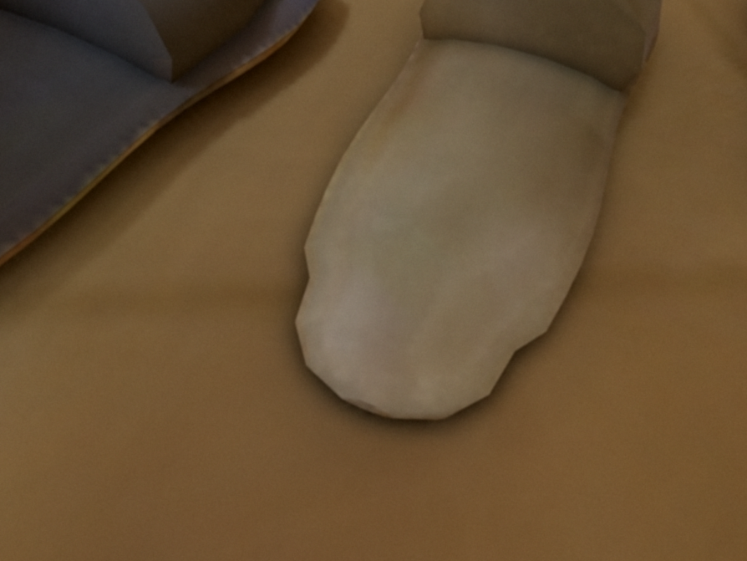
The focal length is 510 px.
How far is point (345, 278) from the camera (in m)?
0.115
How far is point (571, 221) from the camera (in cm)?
12.8
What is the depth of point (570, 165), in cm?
13.6
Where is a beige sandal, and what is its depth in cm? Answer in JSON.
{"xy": [404, 301], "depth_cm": 11.1}
